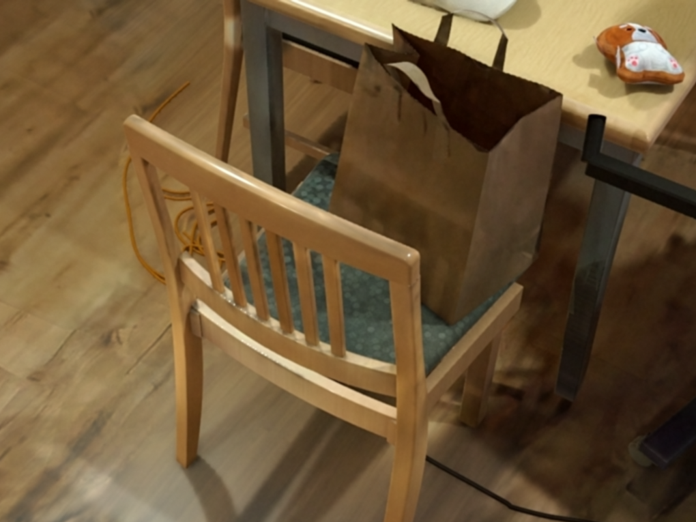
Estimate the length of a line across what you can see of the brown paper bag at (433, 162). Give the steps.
Real size ≈ 33.3 cm
Edges: (342, 143), (549, 186)
Size in the image = √((549 - 342)² + (186 - 143)²) = 211 px
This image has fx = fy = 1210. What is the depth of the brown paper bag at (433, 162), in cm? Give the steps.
Depth = focal length × real size / size in the image = 1210 × 33.3 / 211 = 191.0 cm
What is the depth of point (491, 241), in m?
1.862
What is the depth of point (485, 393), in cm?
230.0
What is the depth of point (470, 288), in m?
1.905
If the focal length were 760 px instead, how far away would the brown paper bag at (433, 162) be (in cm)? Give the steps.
Depth = focal length × real size / size in the image = 760 × 33.3 / 211 = 119.9 cm
